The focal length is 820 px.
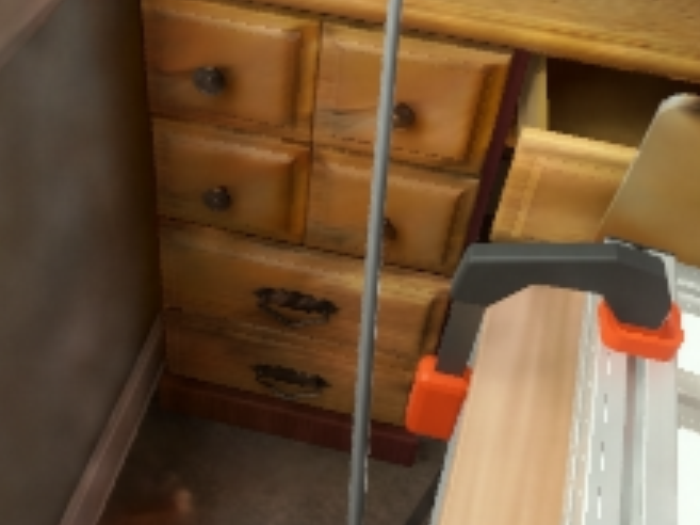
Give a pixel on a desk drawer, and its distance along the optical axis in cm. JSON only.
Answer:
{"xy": [295, 187], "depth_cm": 87.6}

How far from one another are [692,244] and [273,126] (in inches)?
16.27

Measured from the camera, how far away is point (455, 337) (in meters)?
0.429

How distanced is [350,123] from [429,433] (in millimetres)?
395

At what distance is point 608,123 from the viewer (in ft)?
2.669

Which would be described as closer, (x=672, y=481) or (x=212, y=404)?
(x=672, y=481)

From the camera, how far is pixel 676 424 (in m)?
0.371

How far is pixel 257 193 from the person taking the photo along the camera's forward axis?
88.6 cm

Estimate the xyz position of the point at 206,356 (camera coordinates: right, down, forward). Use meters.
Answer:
(-0.197, 0.121, 1.109)

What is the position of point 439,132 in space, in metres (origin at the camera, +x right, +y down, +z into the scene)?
(0.084, -0.128, 0.782)

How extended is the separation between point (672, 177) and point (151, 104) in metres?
0.515

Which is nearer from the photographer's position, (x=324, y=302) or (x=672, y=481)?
(x=672, y=481)

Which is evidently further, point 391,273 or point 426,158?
point 391,273

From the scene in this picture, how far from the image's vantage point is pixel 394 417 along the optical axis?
3.688ft

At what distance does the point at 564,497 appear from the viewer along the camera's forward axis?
379 mm

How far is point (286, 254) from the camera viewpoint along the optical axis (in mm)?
950

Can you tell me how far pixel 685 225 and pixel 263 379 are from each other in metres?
0.672

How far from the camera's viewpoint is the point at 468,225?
0.875 metres
